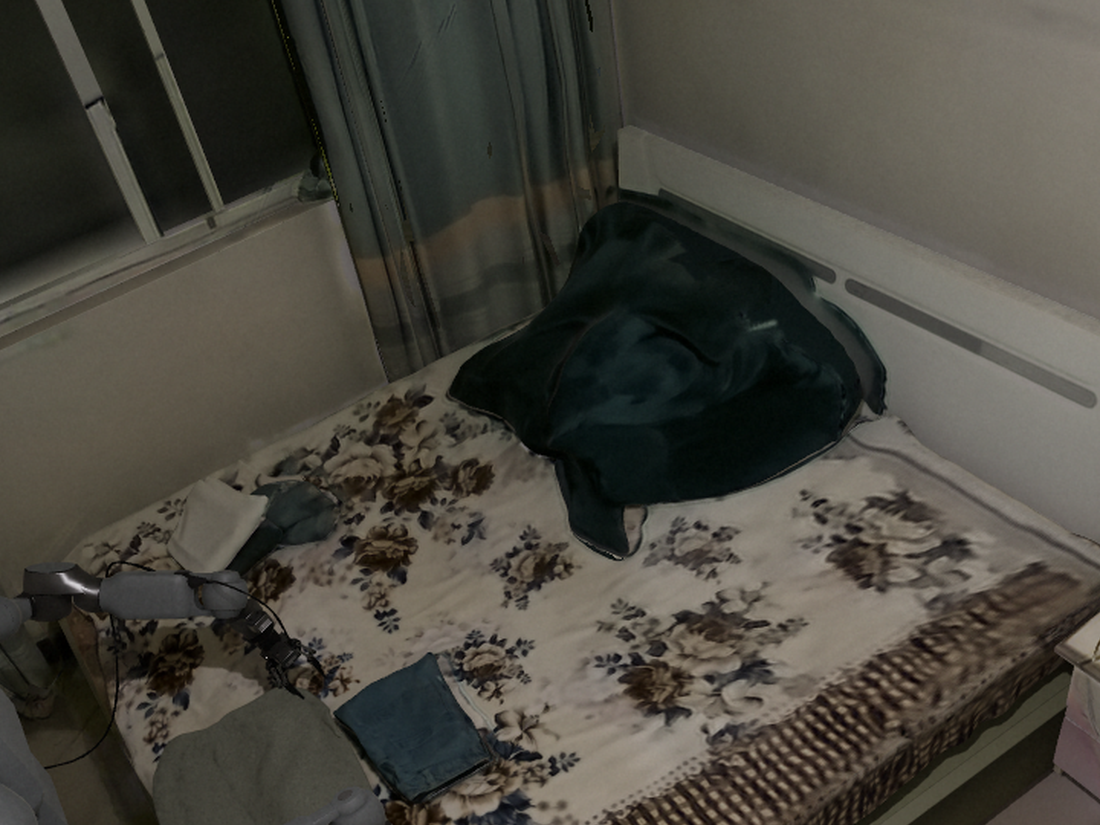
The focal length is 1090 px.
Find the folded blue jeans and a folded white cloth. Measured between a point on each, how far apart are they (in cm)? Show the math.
Folded blue jeans: pixel (413, 708), depth ≈ 238.1 cm
Folded white cloth: pixel (202, 547), depth ≈ 280.3 cm
Difference across the image ≈ 67.9 cm
Depth difference = 280.3 − 238.1 = 42.2 cm
Total distance = √(difference across the image² + depth difference²) = √(67.9² + 42.2²) = 79.9 cm
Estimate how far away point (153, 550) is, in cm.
293.3
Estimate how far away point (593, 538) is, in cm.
272.2
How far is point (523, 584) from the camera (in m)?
2.65
